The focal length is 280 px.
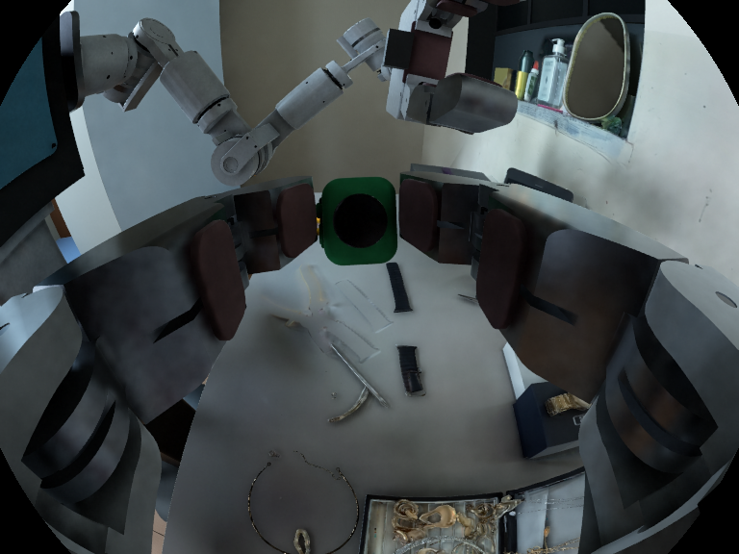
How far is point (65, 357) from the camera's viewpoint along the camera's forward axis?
0.02 m

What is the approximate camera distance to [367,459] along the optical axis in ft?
0.94

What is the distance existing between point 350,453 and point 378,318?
8.78 inches

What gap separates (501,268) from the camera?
0.06 meters

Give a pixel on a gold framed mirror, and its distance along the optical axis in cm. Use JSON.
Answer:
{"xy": [585, 75], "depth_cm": 35.7}

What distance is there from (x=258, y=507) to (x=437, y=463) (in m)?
0.22

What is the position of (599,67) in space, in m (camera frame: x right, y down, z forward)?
(0.465, -0.422, 0.312)

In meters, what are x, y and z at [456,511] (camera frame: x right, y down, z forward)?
(0.094, 0.253, 0.218)

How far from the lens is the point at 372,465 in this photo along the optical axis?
280 millimetres

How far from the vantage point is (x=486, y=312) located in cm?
7.4

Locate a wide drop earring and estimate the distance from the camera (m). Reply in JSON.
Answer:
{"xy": [449, 519], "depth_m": 0.208}

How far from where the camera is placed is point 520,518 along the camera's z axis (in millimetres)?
184

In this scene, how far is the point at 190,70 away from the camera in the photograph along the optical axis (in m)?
0.33

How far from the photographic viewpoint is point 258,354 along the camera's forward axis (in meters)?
0.40

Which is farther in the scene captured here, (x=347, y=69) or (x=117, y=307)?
(x=347, y=69)

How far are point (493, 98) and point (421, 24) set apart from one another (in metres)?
0.17

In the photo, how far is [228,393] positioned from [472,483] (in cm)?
34.4

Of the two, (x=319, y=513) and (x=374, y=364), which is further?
(x=374, y=364)

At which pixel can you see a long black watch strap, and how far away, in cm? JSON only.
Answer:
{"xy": [394, 280], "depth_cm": 52.3}

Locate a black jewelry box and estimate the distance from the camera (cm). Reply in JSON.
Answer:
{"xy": [532, 527], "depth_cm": 16.1}

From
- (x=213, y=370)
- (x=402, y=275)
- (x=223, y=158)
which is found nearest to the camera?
(x=213, y=370)
